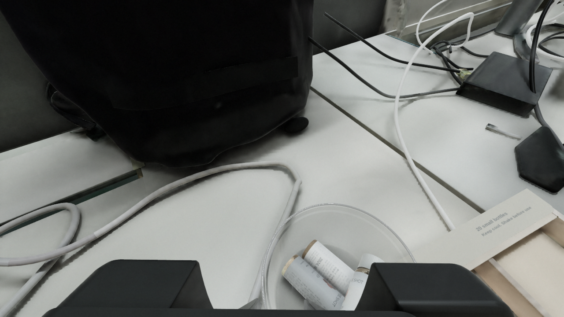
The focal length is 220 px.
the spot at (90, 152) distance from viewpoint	339 mm.
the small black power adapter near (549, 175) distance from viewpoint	296 mm.
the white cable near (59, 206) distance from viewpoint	272 mm.
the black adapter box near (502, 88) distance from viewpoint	402 mm.
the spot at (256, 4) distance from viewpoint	269 mm.
